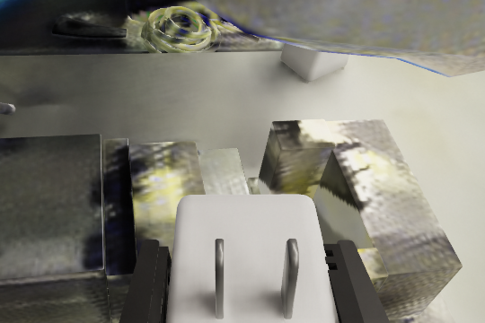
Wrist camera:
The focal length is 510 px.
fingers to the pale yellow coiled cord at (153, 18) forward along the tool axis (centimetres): 29
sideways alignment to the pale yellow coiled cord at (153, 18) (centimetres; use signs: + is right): -5
